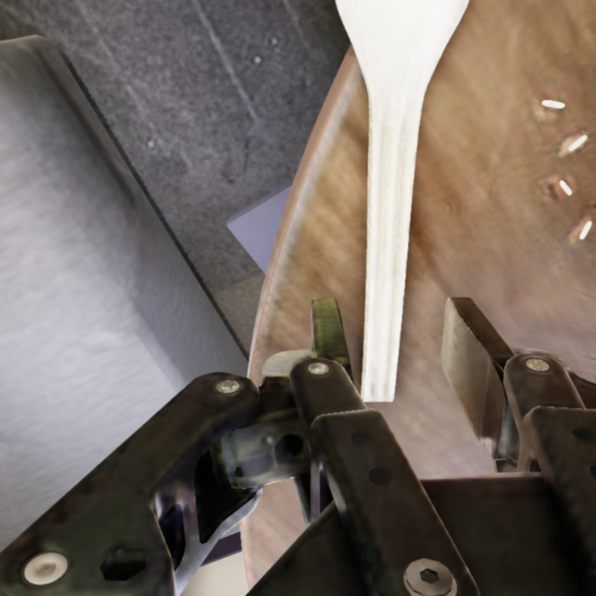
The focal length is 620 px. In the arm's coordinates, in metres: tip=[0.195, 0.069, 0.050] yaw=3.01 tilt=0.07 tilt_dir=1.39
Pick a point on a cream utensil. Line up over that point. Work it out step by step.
Cream utensil: at (400, 78)
Spot straight below the gripper: (381, 303)
Gap right in the picture ~ 0.002 m
Gap up in the picture ~ 0.064 m
Picture right, in the arm's axes = (cos(yaw), sin(yaw)) = (cos(3.01), sin(3.01)) = (-0.991, 0.131)
Picture up, in the arm's axes = (-sin(yaw), cos(yaw)) = (-0.131, -0.991)
Move = gap right * picture right + gap up * picture up = 0.002 * (-0.991, 0.131) + 0.064 * (-0.131, -0.991) = (-0.010, -0.063) m
New position = tip + move = (0.195, 0.069) + (-0.010, -0.063) = (0.185, 0.006) m
Length of the move = sqrt((-0.010)**2 + (-0.063)**2) = 0.064 m
Lined up to begin with (within 0.02 m)? 0.064 >= 0.02, so no
